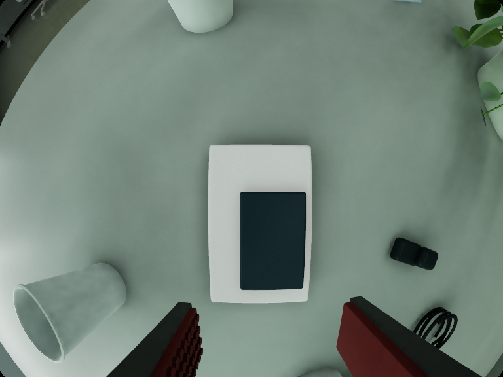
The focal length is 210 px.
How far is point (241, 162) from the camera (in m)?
0.133
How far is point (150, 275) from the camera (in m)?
0.153
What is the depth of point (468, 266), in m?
0.150
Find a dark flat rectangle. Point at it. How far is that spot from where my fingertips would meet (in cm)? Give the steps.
Where the fingertips would meet: at (272, 332), depth ~ 6.3 cm
Dark flat rectangle: at (283, 262), depth ~ 12.4 cm
Forward = object depth - fingertip depth = 12.4 - 6.3 = 6.1 cm
Right of the fingertips ~ 1.2 cm
Down from the fingertips ~ -0.5 cm
Total distance = sqrt(forward**2 + right**2 + down**2) = sqrt(6.1**2 + 1.2**2 + (-0.5)**2) = 6.2 cm
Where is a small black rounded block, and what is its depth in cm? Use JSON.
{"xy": [407, 250], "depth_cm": 13.9}
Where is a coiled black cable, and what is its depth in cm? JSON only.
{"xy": [447, 313], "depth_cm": 12.8}
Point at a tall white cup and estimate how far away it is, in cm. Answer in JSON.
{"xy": [92, 291], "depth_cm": 11.0}
